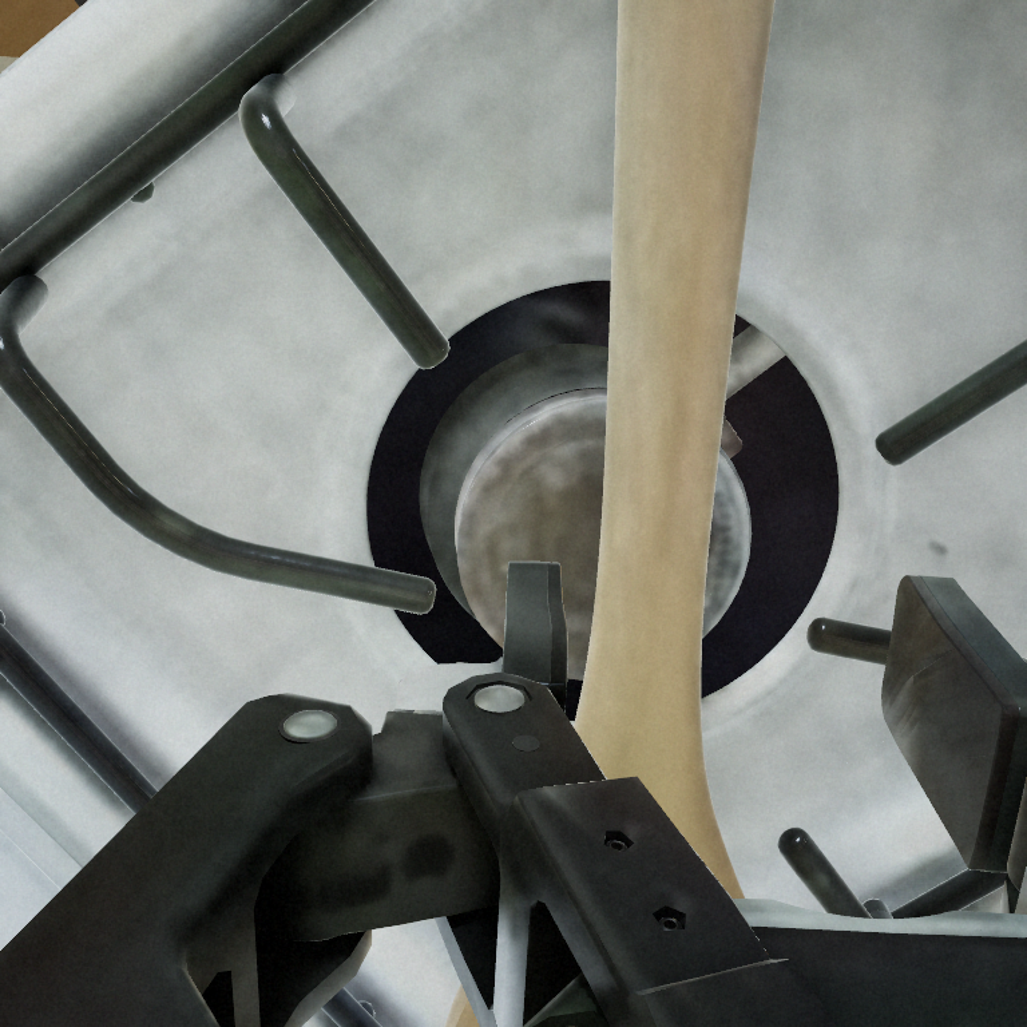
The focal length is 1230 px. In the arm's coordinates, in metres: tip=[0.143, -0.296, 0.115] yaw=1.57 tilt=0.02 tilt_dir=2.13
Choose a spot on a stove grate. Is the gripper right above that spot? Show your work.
Stove grate: pixel (403, 317)
Where the gripper would land: (689, 552)
Gap right in the picture ≈ -0.047 m
Gap up in the picture ≈ 0.034 m
Picture right, in the arm's axes = (cos(yaw), sin(yaw)) = (cos(1.57), sin(1.57)) = (0.001, 1.000)
Picture up, in the arm's axes = (-sin(yaw), cos(yaw)) = (-1.000, 0.001)
Move = gap right × picture right + gap up × picture up = -0.047 × (0.001, 1.000) + 0.034 × (-1.000, 0.001) = (-0.034, -0.047) m
New position = tip + move = (0.143, -0.296) + (-0.034, -0.047) = (0.109, -0.343) m
Length of the move = √((-0.034)² + (-0.047)²) = 0.058 m
Lined up (within 0.02 m)? 0.058 ≥ 0.02, so no
